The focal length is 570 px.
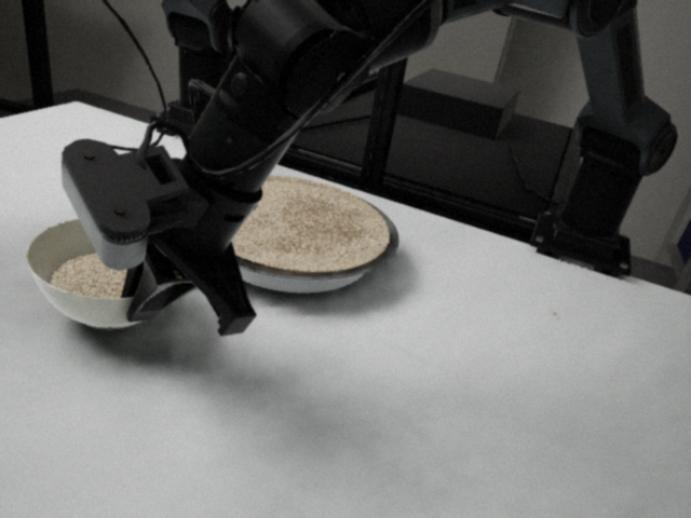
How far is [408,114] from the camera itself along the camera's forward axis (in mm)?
1268

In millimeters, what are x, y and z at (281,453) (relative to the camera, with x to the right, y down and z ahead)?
(-45, 135, 394)

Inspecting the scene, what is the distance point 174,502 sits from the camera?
34.9 centimetres

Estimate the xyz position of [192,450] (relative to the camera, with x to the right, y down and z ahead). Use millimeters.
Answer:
(-103, 130, 384)

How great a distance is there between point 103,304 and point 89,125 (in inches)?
21.94

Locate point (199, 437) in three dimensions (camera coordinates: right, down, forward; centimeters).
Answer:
(-10.2, 12.4, 39.5)

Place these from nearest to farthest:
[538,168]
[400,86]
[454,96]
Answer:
[400,86], [538,168], [454,96]

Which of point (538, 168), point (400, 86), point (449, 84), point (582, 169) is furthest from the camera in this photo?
point (449, 84)

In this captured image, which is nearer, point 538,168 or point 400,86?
point 400,86

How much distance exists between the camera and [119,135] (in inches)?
33.92

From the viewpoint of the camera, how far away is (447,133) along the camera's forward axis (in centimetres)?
121.3

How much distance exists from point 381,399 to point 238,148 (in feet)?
0.757

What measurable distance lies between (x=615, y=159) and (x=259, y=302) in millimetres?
454

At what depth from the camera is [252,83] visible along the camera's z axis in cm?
33.1

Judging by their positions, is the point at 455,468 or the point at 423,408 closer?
the point at 455,468

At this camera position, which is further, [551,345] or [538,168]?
[538,168]

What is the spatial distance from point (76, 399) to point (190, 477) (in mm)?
109

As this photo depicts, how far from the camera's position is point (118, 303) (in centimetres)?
42.5

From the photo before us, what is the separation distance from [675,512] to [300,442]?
27.0cm

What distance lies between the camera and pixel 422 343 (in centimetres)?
52.8

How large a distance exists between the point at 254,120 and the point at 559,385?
356 millimetres

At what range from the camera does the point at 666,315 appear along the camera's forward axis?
0.644 meters

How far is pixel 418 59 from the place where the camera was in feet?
6.922
